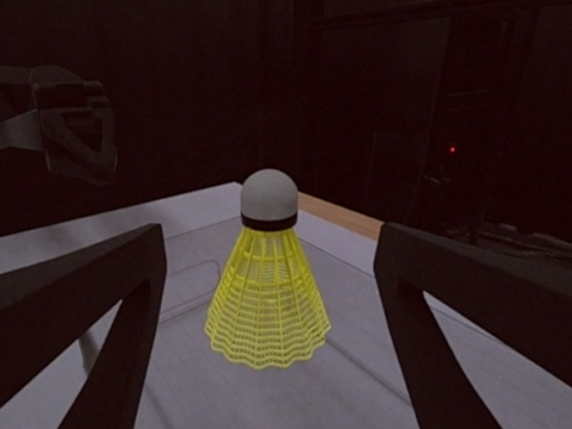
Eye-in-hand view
ok so the yellow shuttlecock at (261, 194) and pixel (40, 29), which one is further away from the camera in this shot
a) pixel (40, 29)
b) the yellow shuttlecock at (261, 194)
a
Which of pixel (7, 396) and pixel (421, 83) is at the greater distance from the camera?
a) pixel (421, 83)
b) pixel (7, 396)
a
Give me the range from the camera to pixel (115, 359).
a) 0.064 m
b) 0.030 m
a
